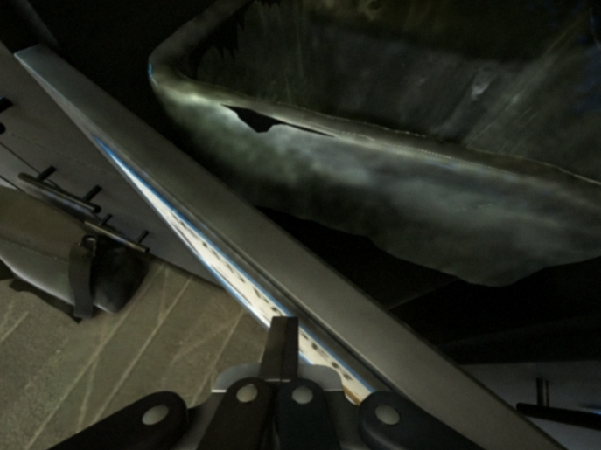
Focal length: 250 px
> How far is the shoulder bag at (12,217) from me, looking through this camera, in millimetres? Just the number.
594
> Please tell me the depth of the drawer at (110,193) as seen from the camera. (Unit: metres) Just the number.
0.379
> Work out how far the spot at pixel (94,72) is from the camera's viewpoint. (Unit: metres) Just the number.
0.207
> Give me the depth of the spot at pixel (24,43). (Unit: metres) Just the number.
0.181
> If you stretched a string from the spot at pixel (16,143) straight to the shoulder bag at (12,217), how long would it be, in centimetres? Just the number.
35.8
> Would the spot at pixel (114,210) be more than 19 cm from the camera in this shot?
yes
